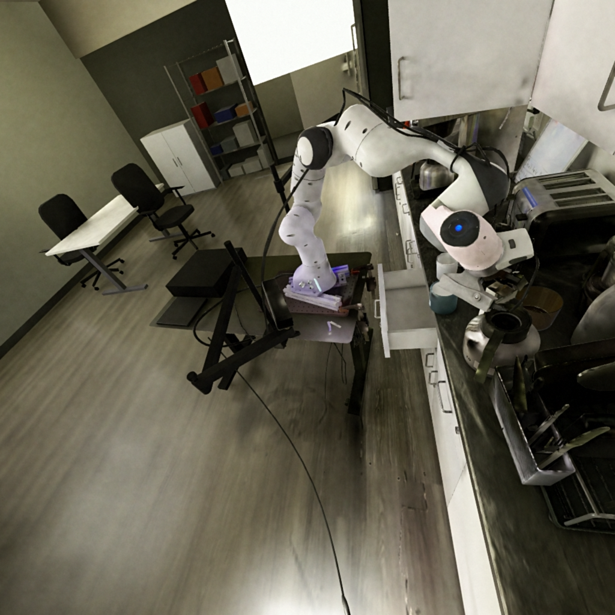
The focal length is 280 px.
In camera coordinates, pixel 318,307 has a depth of 1.27 m.
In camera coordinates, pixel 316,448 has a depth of 1.58 m.
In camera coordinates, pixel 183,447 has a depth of 1.82 m.
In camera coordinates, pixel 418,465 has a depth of 1.39 m.
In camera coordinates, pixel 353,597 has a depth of 1.15 m.
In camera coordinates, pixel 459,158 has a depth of 0.57 m.
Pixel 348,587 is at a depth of 1.17 m.
